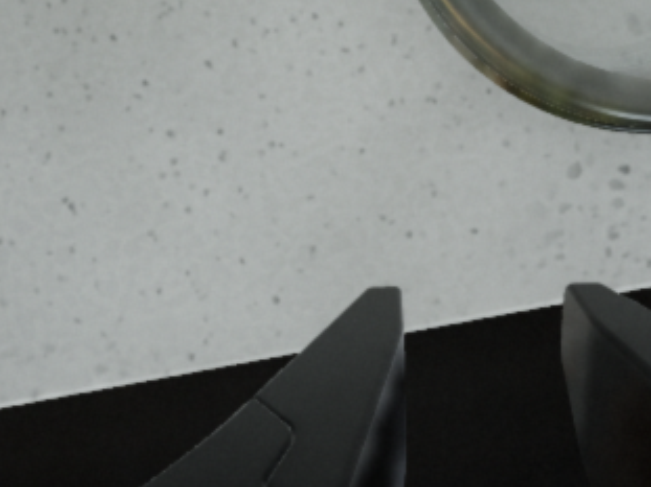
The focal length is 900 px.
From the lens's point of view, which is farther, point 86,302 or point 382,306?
point 86,302

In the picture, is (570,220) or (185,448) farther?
(185,448)

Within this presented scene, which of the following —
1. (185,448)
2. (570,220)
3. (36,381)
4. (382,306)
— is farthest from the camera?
(185,448)

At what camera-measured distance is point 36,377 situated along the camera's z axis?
0.225 metres

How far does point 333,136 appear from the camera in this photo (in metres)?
0.208

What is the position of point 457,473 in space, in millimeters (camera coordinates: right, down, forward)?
(59, 103, 404)

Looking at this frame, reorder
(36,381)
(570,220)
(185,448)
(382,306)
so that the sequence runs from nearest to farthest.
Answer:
(382,306) < (570,220) < (36,381) < (185,448)

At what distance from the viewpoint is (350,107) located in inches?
8.13

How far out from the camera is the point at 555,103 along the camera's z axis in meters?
0.134

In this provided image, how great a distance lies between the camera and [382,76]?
205mm

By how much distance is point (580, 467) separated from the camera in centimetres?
39.6

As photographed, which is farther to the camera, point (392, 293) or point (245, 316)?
point (245, 316)

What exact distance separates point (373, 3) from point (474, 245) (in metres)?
0.060

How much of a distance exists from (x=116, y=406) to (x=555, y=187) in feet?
0.914

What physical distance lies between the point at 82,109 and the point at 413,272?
0.284ft

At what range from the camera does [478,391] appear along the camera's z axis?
398 millimetres

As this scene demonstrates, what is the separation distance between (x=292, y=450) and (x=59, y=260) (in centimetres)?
16.5

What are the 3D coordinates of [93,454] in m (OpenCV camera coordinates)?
(-0.106, 0.097, 0.427)

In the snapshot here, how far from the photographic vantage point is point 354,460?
0.066 meters

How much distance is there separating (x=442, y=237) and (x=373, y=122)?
31mm

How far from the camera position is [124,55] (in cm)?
21.2

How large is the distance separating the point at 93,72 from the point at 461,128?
8.7 cm

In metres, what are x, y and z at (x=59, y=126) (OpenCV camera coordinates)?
(-0.063, -0.028, 0.216)
